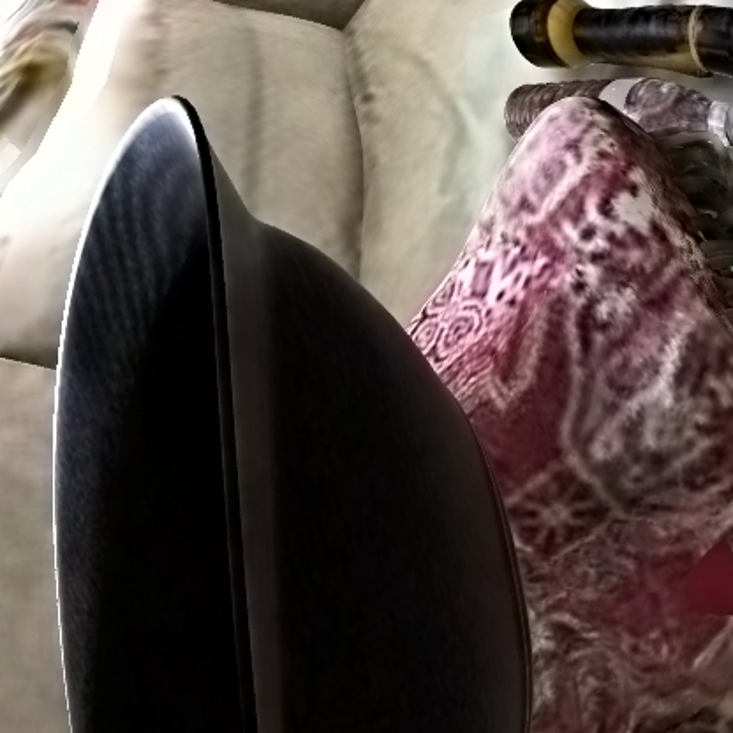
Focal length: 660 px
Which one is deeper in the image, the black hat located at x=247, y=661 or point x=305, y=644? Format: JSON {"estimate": "point x=305, y=644"}
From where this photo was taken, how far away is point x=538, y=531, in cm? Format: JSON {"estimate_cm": 26.7}
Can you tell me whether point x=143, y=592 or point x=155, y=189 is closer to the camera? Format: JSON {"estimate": "point x=155, y=189"}
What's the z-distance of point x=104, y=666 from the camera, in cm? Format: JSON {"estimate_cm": 21.4}
